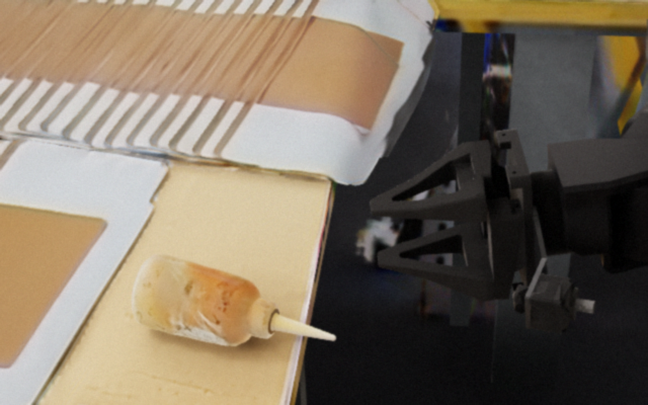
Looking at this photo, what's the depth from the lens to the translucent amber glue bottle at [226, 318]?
88.9cm.

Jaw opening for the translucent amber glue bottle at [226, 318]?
5.9cm.

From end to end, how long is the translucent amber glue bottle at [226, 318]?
10.2cm.

